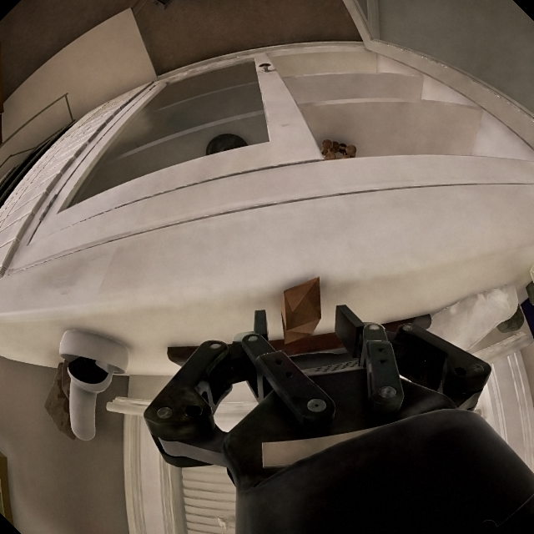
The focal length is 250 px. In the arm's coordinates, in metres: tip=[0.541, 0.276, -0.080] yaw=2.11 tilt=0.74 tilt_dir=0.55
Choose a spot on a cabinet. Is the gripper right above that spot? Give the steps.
Cabinet: pixel (132, 158)
Going straight down, the gripper lands at: (298, 298)
Gap right in the picture ≈ -0.247 m
Gap up in the picture ≈ -0.042 m, ignoring height (the point only appears above the landing spot because of the viewpoint)
Picture right, in the arm's axes = (cos(yaw), sin(yaw)) = (cos(2.11), sin(2.11)) = (-0.513, 0.858)
Picture up, in the arm's axes = (-sin(yaw), cos(yaw)) = (-0.858, -0.513)
Move = gap right · picture right + gap up · picture up = -0.247 · (-0.513, 0.858) + (-0.042) · (-0.858, -0.513) = (0.163, -0.190) m
New position = tip + move = (0.541, 0.276) + (0.163, -0.190) = (0.704, 0.086) m
Length of the move = √(0.163² + (-0.190)²) = 0.250 m
Lined up (within 0.02 m)? 0.250 ≥ 0.02, so no
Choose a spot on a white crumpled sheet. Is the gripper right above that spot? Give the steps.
White crumpled sheet: pixel (483, 306)
Going straight down, the gripper lands at: (298, 298)
Gap right in the picture ≈ 0.232 m
Gap up in the picture ≈ -0.041 m
Picture right, in the arm's axes = (cos(yaw), sin(yaw)) = (cos(2.11), sin(2.11)) = (-0.513, 0.858)
Picture up, in the arm's axes = (-sin(yaw), cos(yaw)) = (-0.858, -0.513)
Move = gap right · picture right + gap up · picture up = 0.232 · (-0.513, 0.858) + (-0.041) · (-0.858, -0.513) = (-0.084, 0.220) m
New position = tip + move = (0.541, 0.276) + (-0.084, 0.220) = (0.457, 0.496) m
Length of the move = √((-0.084)² + 0.220²) = 0.235 m
Lined up (within 0.02 m)? 0.235 ≥ 0.02, so no
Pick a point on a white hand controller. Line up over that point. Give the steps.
White hand controller: pixel (88, 364)
Going straight down, the gripper lands at: (298, 298)
Gap right in the picture ≈ -0.252 m
Gap up in the picture ≈ -0.114 m
Picture right, in the arm's axes = (cos(yaw), sin(yaw)) = (cos(2.11), sin(2.11)) = (-0.513, 0.858)
Picture up, in the arm's axes = (-sin(yaw), cos(yaw)) = (-0.858, -0.513)
Move = gap right · picture right + gap up · picture up = -0.252 · (-0.513, 0.858) + (-0.114) · (-0.858, -0.513) = (0.227, -0.158) m
New position = tip + move = (0.541, 0.276) + (0.227, -0.158) = (0.768, 0.118) m
Length of the move = √(0.227² + (-0.158)²) = 0.277 m
Lined up to begin with (within 0.02 m)? 0.277 ≥ 0.02, so no
